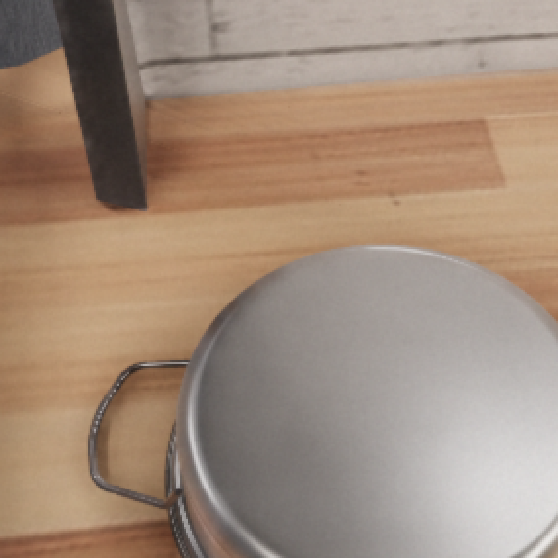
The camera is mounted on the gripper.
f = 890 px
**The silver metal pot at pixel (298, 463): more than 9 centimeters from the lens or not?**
Yes

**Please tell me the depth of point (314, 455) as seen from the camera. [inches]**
I'd say 6.7 inches.

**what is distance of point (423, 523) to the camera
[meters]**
That's 0.161 meters.

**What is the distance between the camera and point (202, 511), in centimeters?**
Somewhere near 16.8 centimeters.

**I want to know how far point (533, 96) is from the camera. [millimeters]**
277 millimeters or so.

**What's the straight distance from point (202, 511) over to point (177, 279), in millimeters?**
It comes to 83 millimeters.

